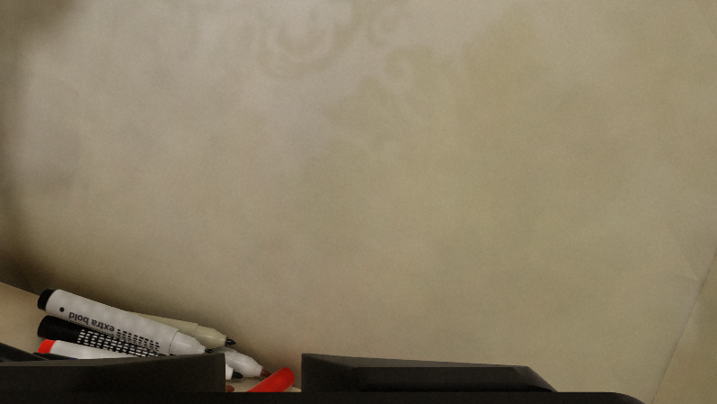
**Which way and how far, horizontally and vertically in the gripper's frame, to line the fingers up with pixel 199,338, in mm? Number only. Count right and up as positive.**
[-58, -75]

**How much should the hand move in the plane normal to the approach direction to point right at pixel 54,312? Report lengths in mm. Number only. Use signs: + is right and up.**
[-159, -54]

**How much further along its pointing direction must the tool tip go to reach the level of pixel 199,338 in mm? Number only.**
227

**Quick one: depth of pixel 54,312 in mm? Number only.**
333

